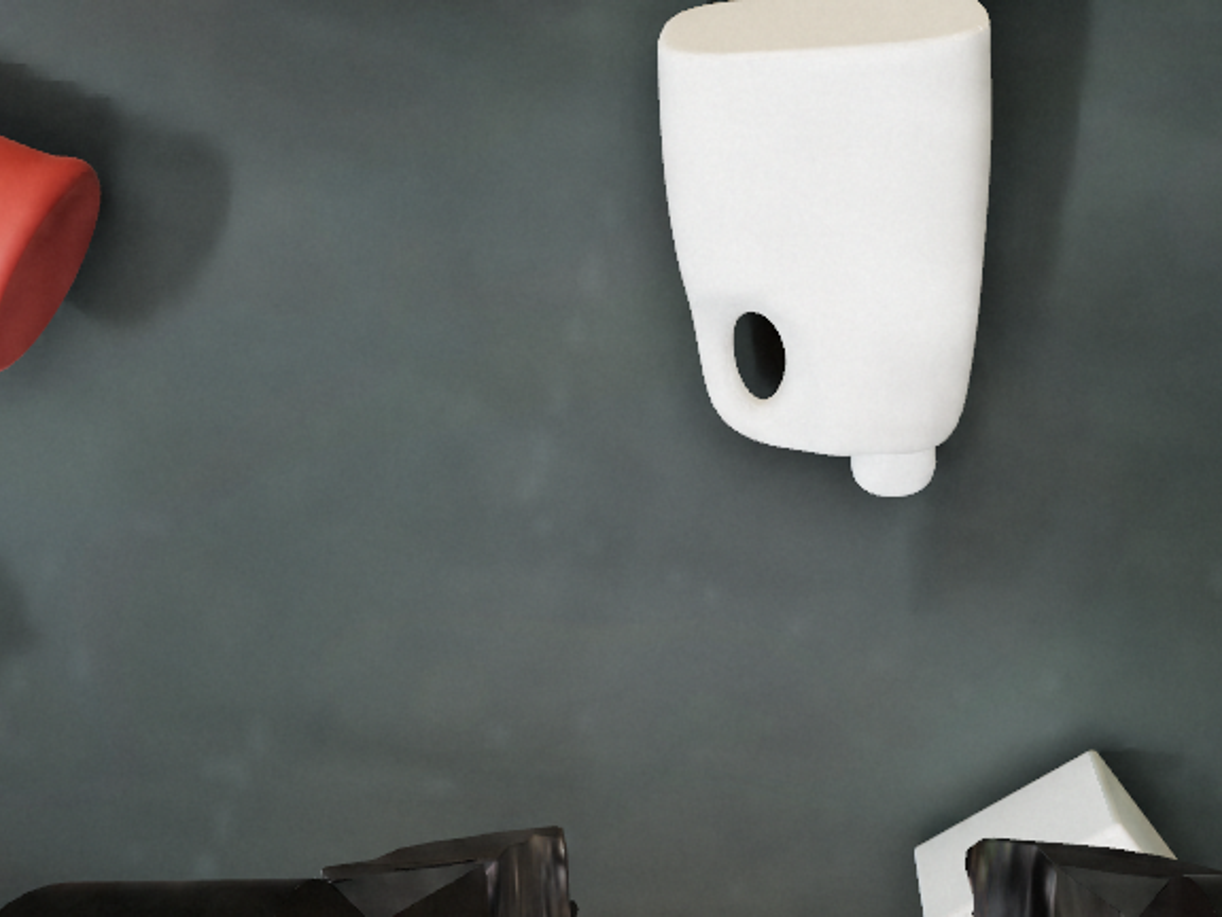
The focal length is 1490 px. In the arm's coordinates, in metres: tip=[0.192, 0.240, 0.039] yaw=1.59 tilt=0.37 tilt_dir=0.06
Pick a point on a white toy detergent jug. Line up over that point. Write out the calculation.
White toy detergent jug: at (796, 115)
Going straight down, the gripper lands at: (766, 566)
Offset right in the image: about 0.004 m
Offset up in the image: about 0.078 m
Image right, in the arm's axes = (cos(yaw), sin(yaw)) = (cos(1.59), sin(1.59)) = (-0.019, 1.000)
Image up, in the arm's axes = (-sin(yaw), cos(yaw)) = (-1.000, -0.019)
Move = offset right * image right + offset up * image up = 0.004 * (-0.019, 1.000) + 0.078 * (-1.000, -0.019) = (-0.078, 0.003) m
New position = tip + move = (0.192, 0.240) + (-0.078, 0.003) = (0.114, 0.243) m
Length of the move = sqrt((-0.078)^2 + 0.003^2) = 0.078 m
Lined up already (within 0.02 m)? 0.078 >= 0.02, so no
